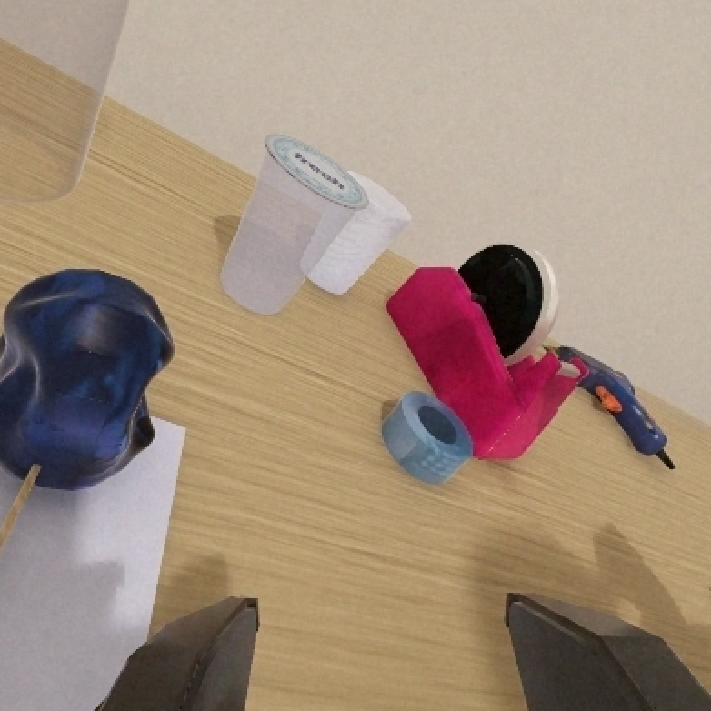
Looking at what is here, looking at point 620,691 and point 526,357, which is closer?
point 620,691

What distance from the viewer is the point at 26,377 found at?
7.51 inches

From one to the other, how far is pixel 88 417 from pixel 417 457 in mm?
202

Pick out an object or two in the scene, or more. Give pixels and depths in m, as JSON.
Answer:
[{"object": "dark blue artificial flower", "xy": [70, 333], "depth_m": 0.185}, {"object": "sealed plastic cup", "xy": [299, 220], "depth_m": 0.331}, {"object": "pink tape dispenser", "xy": [491, 424], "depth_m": 0.386}]

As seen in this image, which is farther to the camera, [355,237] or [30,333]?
[355,237]

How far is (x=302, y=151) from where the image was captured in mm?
353

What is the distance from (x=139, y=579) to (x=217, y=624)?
156 mm

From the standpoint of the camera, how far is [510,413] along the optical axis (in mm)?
377

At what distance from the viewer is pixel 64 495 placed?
21.1 cm

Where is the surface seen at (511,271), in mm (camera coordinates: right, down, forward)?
(116, -60, 416)

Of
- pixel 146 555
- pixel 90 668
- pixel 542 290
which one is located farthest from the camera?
pixel 542 290

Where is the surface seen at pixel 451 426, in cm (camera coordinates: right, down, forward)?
(6.5, 4.8, 36.3)

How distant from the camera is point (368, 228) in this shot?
418 millimetres

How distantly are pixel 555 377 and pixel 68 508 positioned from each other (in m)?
0.297

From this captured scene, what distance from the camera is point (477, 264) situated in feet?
1.457

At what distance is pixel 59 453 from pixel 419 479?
0.214 metres

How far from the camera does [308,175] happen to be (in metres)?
0.328

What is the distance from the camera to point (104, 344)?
189mm
